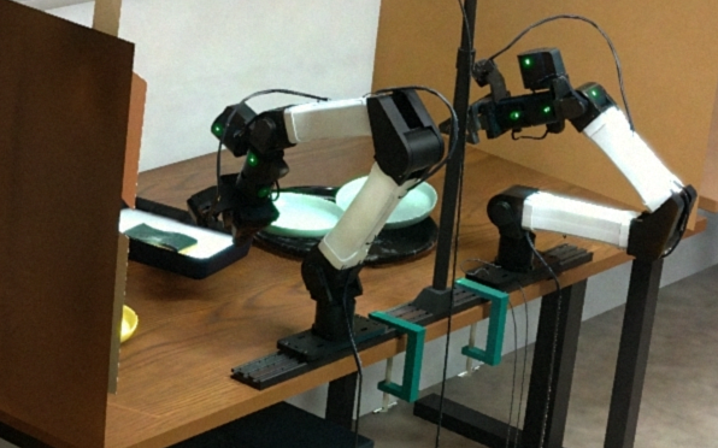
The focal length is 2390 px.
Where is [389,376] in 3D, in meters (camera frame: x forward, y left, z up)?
(3.875, -0.050, -0.247)

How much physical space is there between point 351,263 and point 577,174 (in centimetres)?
108.0

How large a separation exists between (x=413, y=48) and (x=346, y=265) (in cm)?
127.2

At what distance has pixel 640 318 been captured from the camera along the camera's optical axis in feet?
15.002

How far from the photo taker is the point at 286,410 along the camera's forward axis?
4307 millimetres

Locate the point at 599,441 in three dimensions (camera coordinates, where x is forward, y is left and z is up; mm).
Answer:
(5336, -537, -486)

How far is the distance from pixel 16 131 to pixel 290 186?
1245 millimetres

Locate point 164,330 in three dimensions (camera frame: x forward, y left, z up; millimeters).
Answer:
(3771, 307, -168)

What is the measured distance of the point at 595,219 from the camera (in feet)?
13.142

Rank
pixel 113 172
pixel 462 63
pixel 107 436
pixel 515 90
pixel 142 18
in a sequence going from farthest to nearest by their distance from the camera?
pixel 515 90 → pixel 142 18 → pixel 462 63 → pixel 107 436 → pixel 113 172

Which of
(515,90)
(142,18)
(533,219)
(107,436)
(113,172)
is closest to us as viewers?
(113,172)

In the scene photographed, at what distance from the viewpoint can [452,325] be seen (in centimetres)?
395.5

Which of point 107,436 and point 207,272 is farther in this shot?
point 207,272

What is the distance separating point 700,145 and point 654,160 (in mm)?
520

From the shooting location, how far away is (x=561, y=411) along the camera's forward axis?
16.895 ft

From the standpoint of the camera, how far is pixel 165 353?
368.7 centimetres

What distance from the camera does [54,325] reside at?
332.0 centimetres

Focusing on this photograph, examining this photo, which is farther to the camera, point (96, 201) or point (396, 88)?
point (396, 88)

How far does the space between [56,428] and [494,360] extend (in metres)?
0.929

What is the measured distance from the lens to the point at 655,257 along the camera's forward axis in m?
3.946

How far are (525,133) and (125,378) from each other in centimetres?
139.2

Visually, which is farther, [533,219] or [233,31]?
[233,31]

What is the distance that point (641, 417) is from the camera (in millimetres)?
5486
